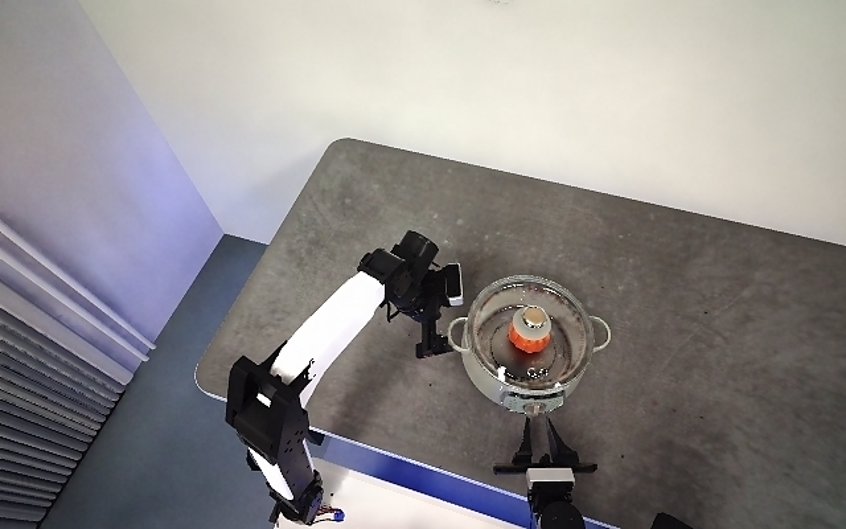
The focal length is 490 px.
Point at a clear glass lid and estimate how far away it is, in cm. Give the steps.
Location: (514, 331)
Edges: (466, 333), (593, 333)
Apparent span = 593 - 466 = 127 px
Physical span ≈ 23.4 cm
Depth = focal length × physical span / apparent span = 490 × 23.4 / 127 = 90.3 cm
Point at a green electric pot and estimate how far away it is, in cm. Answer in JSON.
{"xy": [501, 396], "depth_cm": 89.8}
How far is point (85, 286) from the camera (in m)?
1.514
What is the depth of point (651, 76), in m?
0.971
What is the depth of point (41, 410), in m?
1.440
